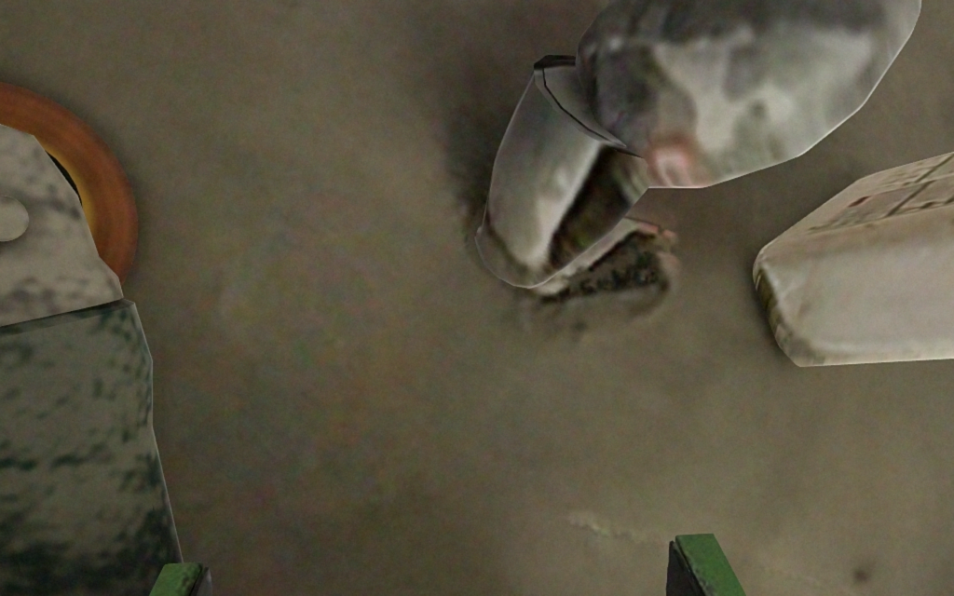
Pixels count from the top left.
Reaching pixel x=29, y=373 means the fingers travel 12.3 cm to the left, 0.8 cm up and 8.0 cm forward.
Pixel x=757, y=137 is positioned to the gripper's right.
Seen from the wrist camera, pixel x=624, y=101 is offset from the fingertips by 8.5 cm to the right.
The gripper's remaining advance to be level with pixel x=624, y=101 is 20.4 cm.
